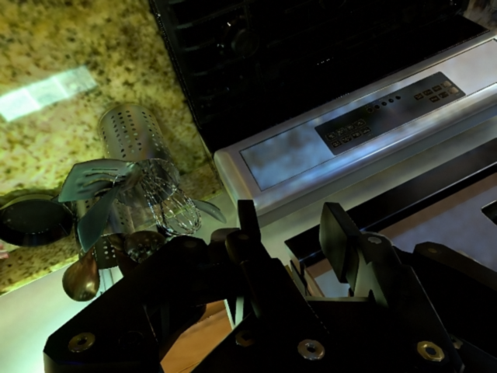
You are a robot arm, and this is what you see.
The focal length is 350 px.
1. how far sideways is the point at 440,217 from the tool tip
157mm right
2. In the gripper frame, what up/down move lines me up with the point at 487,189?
37mm down
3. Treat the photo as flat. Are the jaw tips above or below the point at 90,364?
above
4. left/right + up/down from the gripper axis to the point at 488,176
226mm right, then 33mm down
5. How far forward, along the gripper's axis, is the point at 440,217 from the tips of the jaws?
~120mm
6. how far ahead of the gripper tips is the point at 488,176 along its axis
~162mm
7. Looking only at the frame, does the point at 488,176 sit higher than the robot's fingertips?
yes
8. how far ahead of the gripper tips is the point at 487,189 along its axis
~135mm
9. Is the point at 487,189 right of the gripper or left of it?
right
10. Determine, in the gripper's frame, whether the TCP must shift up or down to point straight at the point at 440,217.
down
